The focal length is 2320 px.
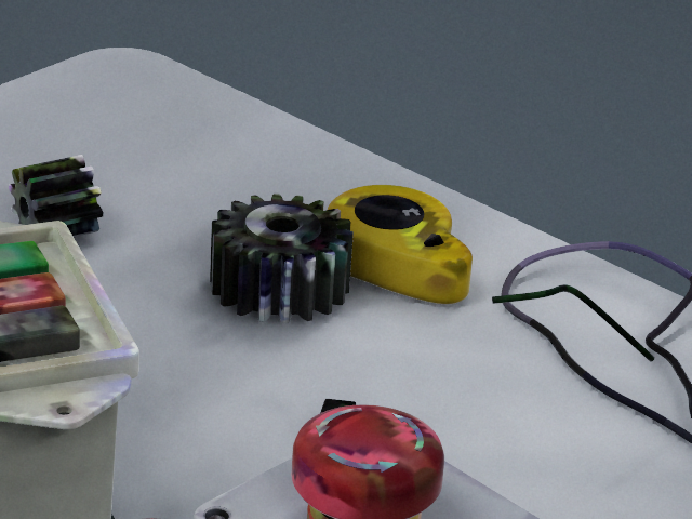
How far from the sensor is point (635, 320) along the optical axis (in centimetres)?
83.3

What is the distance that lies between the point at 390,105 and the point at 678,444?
1.961 meters

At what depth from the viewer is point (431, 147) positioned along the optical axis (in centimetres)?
262.4

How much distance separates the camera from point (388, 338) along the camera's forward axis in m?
0.813

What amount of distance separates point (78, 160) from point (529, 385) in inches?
7.49

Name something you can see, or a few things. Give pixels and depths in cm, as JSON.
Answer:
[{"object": "small yellow tape measure", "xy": [400, 249], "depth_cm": 83.0}, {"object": "small black gear", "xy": [36, 201], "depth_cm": 83.8}, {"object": "black power adapter", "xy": [642, 349], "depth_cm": 72.3}]

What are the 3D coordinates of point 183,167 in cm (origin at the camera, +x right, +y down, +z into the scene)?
(-6.4, -3.6, 91.4)

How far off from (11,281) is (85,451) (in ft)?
0.185

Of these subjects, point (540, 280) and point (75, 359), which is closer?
point (75, 359)

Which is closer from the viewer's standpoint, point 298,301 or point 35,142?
point 298,301

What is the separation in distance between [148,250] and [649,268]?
1.608 m

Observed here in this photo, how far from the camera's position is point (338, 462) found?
1.933 ft

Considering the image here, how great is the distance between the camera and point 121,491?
28.60 inches

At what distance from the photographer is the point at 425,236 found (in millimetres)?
839

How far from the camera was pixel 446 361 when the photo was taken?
2.631 ft

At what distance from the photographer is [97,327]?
68.3 cm

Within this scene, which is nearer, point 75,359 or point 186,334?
point 75,359

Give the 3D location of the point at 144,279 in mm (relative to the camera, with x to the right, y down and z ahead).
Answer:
(-73, 7, 838)
